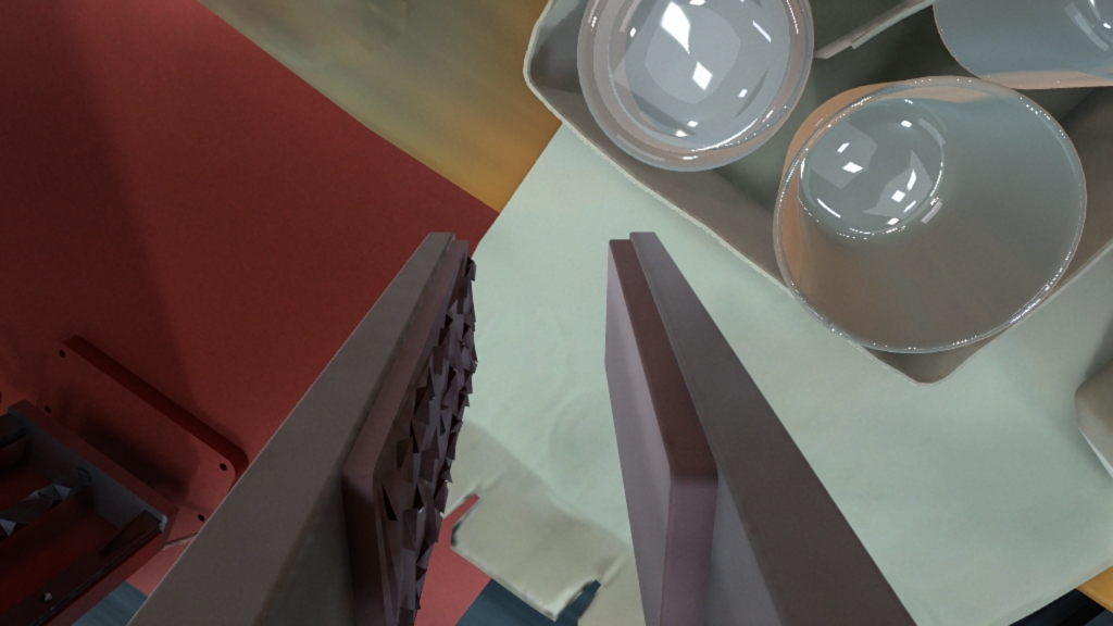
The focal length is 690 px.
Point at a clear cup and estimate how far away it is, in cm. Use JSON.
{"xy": [886, 202], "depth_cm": 17.1}
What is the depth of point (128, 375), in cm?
51.4
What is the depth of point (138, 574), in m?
0.577
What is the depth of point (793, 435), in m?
0.210
